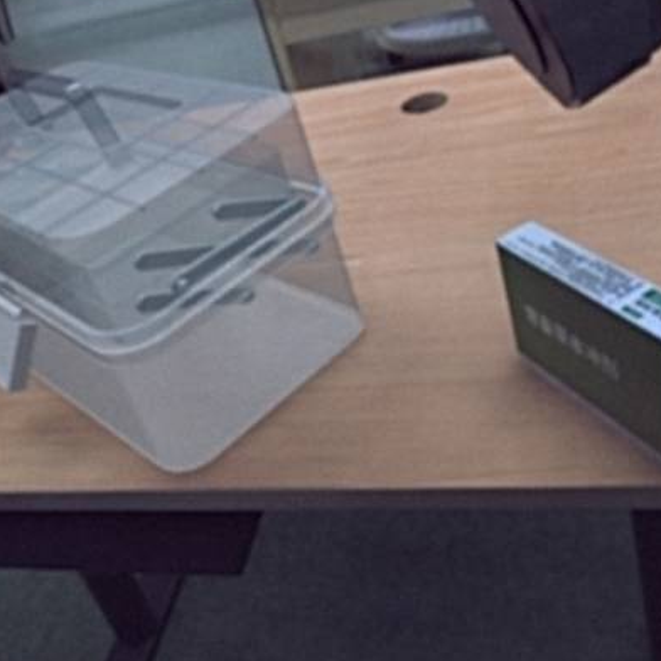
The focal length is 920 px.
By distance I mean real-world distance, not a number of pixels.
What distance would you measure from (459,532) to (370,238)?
0.642 m

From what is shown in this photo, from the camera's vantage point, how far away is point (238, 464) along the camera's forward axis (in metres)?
0.575

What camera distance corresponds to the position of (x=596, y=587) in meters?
1.160

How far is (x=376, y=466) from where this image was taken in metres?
0.545

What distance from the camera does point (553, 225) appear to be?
0.692 m

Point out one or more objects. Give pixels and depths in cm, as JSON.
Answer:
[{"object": "clear plastic storage box", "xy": [157, 206], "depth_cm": 49.5}]

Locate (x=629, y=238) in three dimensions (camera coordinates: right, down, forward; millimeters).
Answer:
(210, -66, 655)

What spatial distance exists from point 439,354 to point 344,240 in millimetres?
179

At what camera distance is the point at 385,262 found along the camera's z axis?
2.332 feet

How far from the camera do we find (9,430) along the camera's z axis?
0.663 meters

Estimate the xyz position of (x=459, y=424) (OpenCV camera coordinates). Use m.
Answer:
(0.075, 0.053, 0.555)

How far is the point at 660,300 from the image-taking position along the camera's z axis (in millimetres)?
456

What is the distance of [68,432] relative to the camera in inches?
25.33

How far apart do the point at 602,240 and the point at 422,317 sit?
0.142m

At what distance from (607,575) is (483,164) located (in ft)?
1.994
